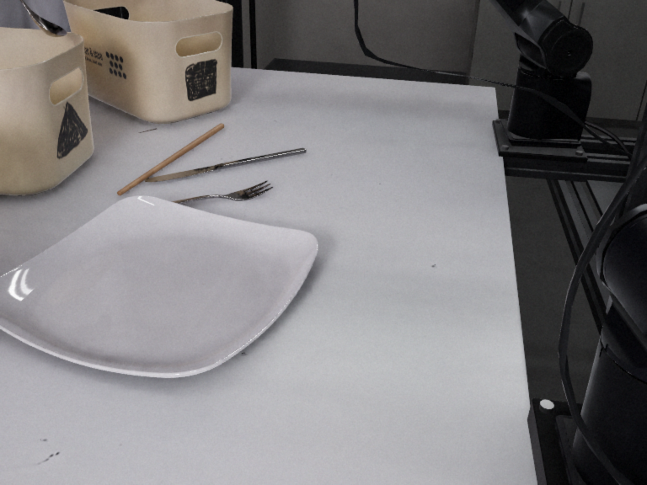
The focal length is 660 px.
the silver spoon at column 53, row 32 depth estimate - 743 mm
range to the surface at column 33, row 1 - 1181 mm
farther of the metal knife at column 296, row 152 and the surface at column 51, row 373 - the metal knife at column 296, row 152
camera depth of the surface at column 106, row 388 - 470 mm
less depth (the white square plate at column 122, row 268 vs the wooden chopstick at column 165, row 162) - the white square plate
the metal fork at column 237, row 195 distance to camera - 739 mm
